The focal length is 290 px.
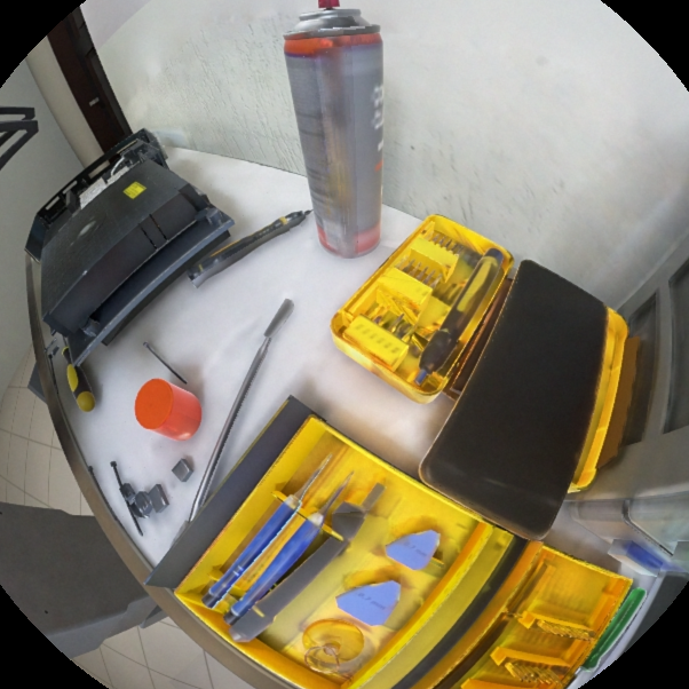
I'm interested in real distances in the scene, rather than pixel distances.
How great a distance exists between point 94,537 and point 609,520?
0.57 meters

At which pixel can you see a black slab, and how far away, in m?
[527,402], 0.134 m

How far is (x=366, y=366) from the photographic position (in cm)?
18.2

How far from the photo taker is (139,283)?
0.18 m

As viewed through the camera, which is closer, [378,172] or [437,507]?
[437,507]

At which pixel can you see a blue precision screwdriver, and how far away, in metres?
(292, 554), 0.122 metres

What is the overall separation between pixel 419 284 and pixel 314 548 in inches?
6.88

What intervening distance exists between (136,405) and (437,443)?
17.6 cm

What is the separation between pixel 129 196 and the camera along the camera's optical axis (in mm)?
186

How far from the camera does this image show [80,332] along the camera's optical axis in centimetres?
17.1

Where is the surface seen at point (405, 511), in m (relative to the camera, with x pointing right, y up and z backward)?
(0.034, -0.094, -0.143)

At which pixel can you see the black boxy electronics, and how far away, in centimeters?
[82,280], 14.8 centimeters

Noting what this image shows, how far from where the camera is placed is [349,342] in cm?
17.4

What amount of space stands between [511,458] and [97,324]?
288mm

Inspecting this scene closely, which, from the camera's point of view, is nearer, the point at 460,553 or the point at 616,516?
the point at 616,516

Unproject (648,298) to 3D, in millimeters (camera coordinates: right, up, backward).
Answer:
(241, 34, -139)

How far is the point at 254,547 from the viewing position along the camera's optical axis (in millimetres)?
123

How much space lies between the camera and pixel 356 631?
10.9 centimetres

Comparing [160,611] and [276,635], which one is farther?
[160,611]

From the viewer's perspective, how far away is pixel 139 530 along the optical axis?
139 mm
